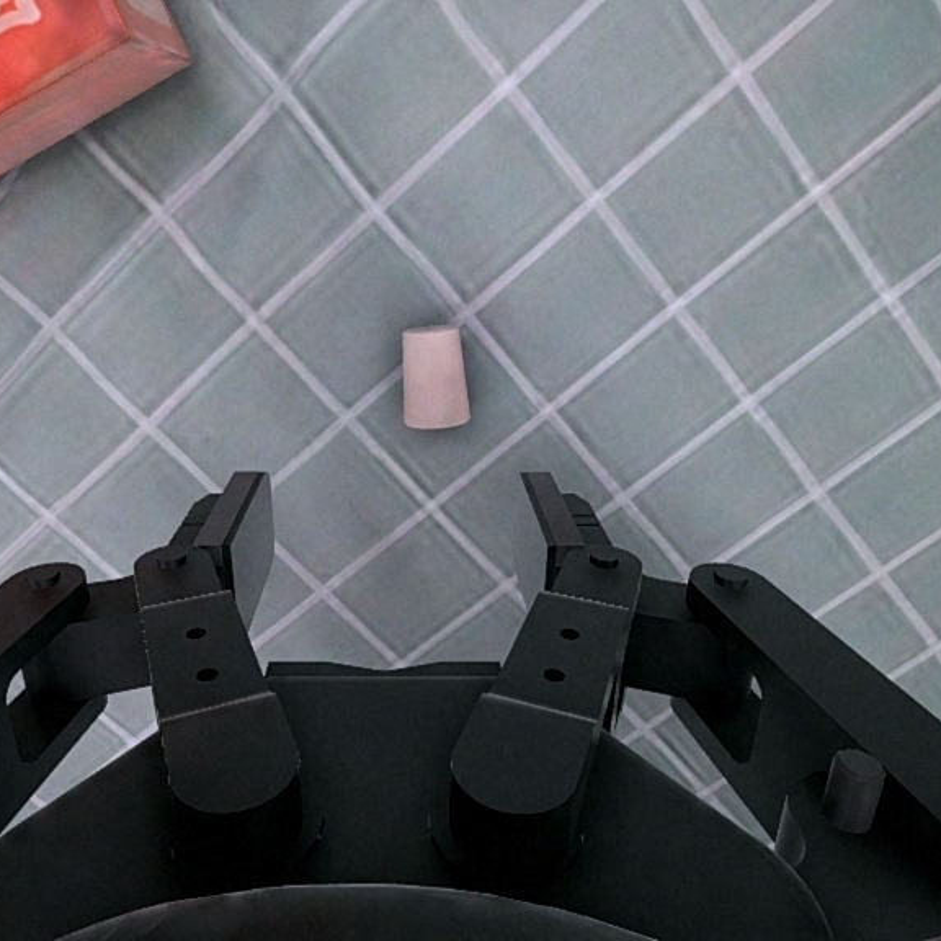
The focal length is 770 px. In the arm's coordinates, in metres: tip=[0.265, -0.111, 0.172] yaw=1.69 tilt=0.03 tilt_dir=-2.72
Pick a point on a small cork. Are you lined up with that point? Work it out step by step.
Small cork: pixel (433, 356)
Spot straight below the gripper: (398, 417)
Gap right in the picture ≈ 0.010 m
Gap up in the picture ≈ 0.023 m
Picture right, in the arm's axes = (cos(yaw), sin(yaw)) = (cos(1.69), sin(1.69)) = (-0.119, 0.993)
Picture up, in the arm's axes = (-sin(yaw), cos(yaw)) = (-0.993, -0.119)
Move = gap right · picture right + gap up · picture up = 0.010 · (-0.119, 0.993) + 0.023 · (-0.993, -0.119) = (-0.024, 0.007) m
Target = tip + move = (0.265, -0.111) + (-0.024, 0.007) = (0.241, -0.104) m
Distance to move = √((-0.024)² + 0.007²) = 0.025 m
Lined up (within 0.02 m)? 0.025 ≥ 0.02, so no
